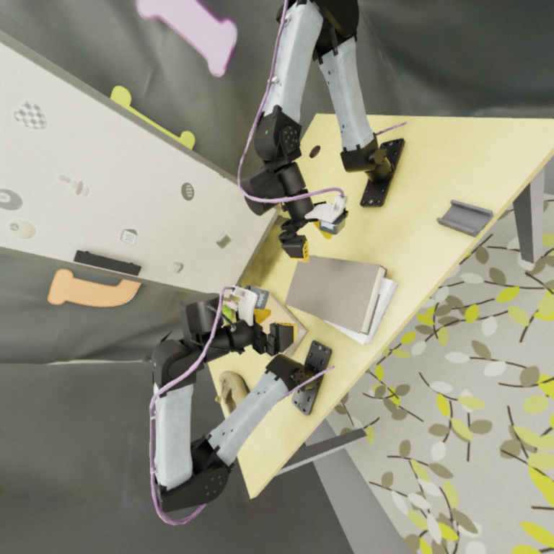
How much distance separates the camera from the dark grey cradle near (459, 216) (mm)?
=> 505
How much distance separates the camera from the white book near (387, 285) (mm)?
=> 552
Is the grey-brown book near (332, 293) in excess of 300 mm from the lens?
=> yep
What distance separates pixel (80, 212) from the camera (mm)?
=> 544
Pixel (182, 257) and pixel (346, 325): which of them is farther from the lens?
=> pixel (182, 257)
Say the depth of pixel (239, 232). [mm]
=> 768
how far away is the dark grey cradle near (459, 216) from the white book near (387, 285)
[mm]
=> 207
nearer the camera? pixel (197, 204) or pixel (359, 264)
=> pixel (359, 264)
